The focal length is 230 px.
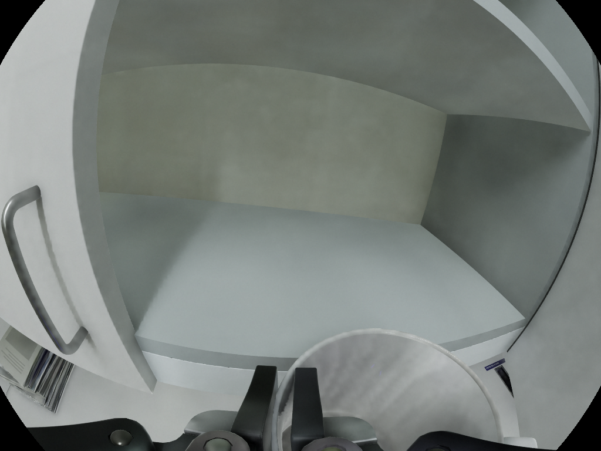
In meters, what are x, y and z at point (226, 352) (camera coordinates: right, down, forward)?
(-0.051, 0.087, 0.139)

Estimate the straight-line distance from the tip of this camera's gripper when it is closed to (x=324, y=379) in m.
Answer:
0.032

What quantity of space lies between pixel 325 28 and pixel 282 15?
43 mm

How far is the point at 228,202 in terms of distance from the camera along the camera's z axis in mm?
417

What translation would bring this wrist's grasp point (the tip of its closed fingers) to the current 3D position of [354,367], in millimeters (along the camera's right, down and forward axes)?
(32, 11, 29)

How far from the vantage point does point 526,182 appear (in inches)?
8.35

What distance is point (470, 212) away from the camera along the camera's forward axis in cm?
32.7

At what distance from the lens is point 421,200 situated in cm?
45.3

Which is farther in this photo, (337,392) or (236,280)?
(236,280)

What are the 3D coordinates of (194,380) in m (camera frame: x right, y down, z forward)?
(-0.089, 0.130, 0.153)

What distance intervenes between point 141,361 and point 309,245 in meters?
0.236

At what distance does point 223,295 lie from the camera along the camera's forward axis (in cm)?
19.3

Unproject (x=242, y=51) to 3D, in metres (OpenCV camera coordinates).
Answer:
(-0.080, -0.240, 0.255)

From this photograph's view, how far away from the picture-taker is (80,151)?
71mm

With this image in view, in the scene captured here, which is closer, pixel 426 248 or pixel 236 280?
pixel 236 280

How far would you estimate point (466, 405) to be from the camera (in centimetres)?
6.4

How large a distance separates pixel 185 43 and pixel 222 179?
0.242 m

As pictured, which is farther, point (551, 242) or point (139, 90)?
point (139, 90)

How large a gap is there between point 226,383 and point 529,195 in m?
0.411

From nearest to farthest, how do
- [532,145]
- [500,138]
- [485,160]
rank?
1. [532,145]
2. [500,138]
3. [485,160]

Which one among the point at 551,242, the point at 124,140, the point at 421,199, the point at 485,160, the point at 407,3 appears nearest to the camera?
the point at 407,3

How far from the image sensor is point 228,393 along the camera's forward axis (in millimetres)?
164

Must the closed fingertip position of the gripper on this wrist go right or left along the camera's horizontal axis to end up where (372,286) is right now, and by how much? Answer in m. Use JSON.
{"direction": "right", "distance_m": 0.083}

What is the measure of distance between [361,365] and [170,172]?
0.427 metres

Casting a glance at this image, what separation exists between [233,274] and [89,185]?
0.534 ft

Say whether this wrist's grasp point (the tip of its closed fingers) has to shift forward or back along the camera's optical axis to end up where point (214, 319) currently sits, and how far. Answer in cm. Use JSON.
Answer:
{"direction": "forward", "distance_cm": 9.5}

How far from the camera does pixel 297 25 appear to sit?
0.167 meters
